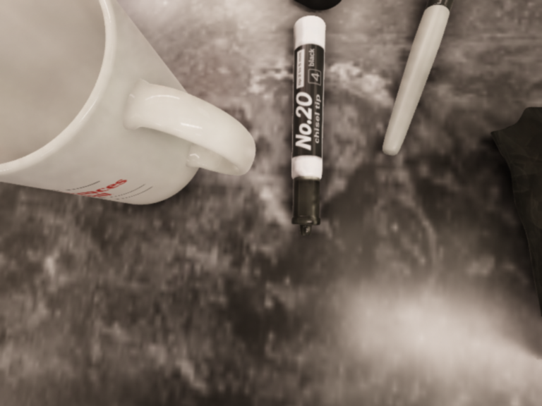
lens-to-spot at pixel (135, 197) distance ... 6.3 in
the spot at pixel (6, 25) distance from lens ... 5.0 in
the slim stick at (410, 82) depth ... 6.5 in
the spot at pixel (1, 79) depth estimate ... 5.3 in
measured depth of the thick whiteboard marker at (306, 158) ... 6.4 in
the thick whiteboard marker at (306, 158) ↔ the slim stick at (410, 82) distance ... 2.8 in
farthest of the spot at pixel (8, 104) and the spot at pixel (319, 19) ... The spot at pixel (319, 19)
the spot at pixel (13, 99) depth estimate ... 5.6 in
